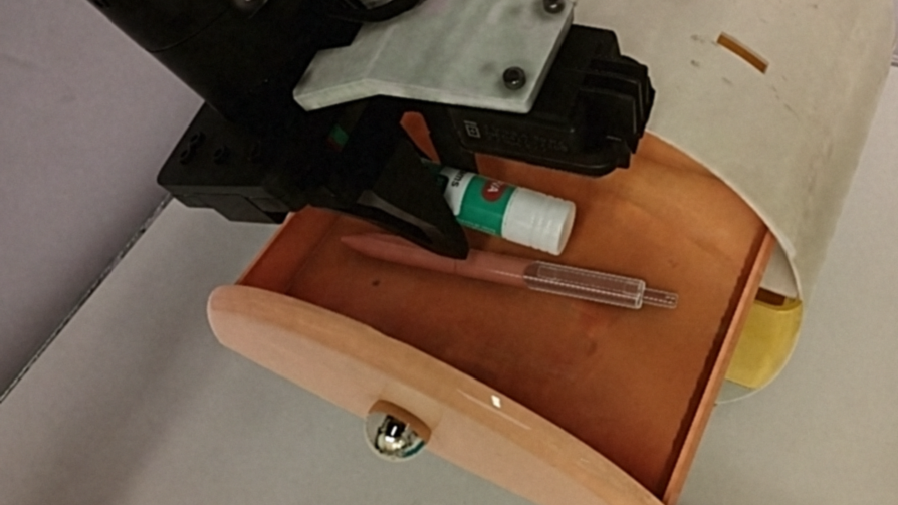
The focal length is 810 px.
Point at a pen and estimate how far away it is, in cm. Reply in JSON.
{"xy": [521, 268], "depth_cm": 33.6}
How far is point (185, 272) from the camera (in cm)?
58.5
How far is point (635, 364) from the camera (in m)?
0.321
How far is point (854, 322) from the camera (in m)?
0.511
